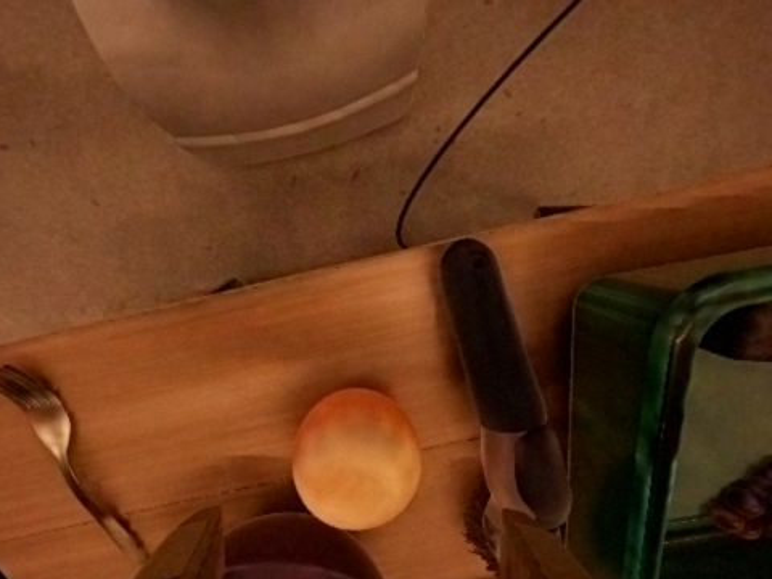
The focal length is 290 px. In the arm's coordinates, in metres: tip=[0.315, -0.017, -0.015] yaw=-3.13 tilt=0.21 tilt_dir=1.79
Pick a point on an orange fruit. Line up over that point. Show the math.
Orange fruit: at (353, 480)
Where the gripper would land: (359, 466)
Offset right in the image ≈ -0.003 m
Offset up in the image ≈ -0.011 m
Image right, in the arm's axes = (cos(yaw), sin(yaw)) = (cos(-3.13), sin(-3.13)) = (-1.000, -0.012)
Image up, in the arm's axes = (-sin(yaw), cos(yaw)) = (0.012, -1.000)
Move = offset right × image right + offset up × image up = -0.003 × (-1.000, -0.012) + (-0.011) × (0.012, -1.000) = (0.003, 0.011) m
Goal = tip + move = (0.315, -0.017) + (0.003, 0.011) = (0.318, -0.006) m
Length of the move = √(0.003² + 0.011²) = 0.011 m
Already lined up (within 0.02 m)? 0.011 < 0.02, so yes
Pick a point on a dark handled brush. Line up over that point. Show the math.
Dark handled brush: at (505, 430)
Where the gripper would land: (359, 466)
Offset right in the image ≈ 0.077 m
Offset up in the image ≈ 0.007 m
Image right, in the arm's axes = (cos(yaw), sin(yaw)) = (cos(-3.13), sin(-3.13)) = (-1.000, -0.012)
Image up, in the arm's axes = (-sin(yaw), cos(yaw)) = (0.012, -1.000)
Move = offset right × image right + offset up × image up = 0.077 × (-1.000, -0.012) + 0.007 × (0.012, -1.000) = (-0.077, -0.008) m
Goal = tip + move = (0.315, -0.017) + (-0.077, -0.008) = (0.238, -0.025) m
Length of the move = √((-0.077)² + (-0.008)²) = 0.077 m
Already lined up (within 0.02 m)? 0.077 ≥ 0.02, so no
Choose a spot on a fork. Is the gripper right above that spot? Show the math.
Fork: at (57, 430)
Where the gripper would land: (359, 466)
Offset right in the image ≈ -0.196 m
Offset up in the image ≈ -0.019 m (as if seen from straight overhead; perspective puts the point's pixel above the landing spot)
Image right, in the arm's axes = (cos(yaw), sin(yaw)) = (cos(-3.13), sin(-3.13)) = (-1.000, -0.012)
Image up, in the arm's axes = (-sin(yaw), cos(yaw)) = (0.012, -1.000)
Move = offset right × image right + offset up × image up = -0.196 × (-1.000, -0.012) + (-0.019) × (0.012, -1.000) = (0.196, 0.021) m
Goal = tip + move = (0.315, -0.017) + (0.196, 0.021) = (0.511, 0.004) m
Length of the move = √(0.196² + 0.021²) = 0.197 m
Lined up (within 0.02 m)? 0.197 ≥ 0.02, so no
